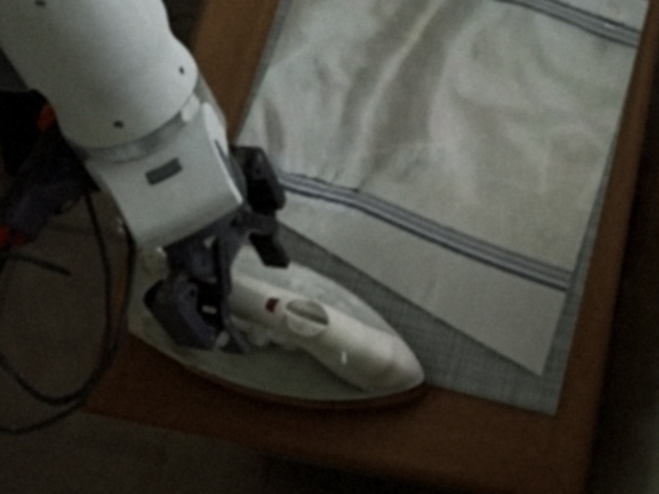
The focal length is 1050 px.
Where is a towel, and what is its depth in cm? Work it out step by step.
Position in the image: (424, 97)
Endpoints: (269, 64), (599, 183)
Apparent span = sqrt((599 - 269)^2 + (183 - 64)^2) = 351 px
Physical span: about 31.6 cm
Distance = focal length * physical span / apparent span = 1050 * 31.6 / 351 = 94.5 cm
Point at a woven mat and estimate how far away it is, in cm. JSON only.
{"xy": [483, 367], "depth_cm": 86.8}
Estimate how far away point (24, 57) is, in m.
0.55
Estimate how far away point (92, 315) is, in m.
1.55
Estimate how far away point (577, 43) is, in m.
0.94
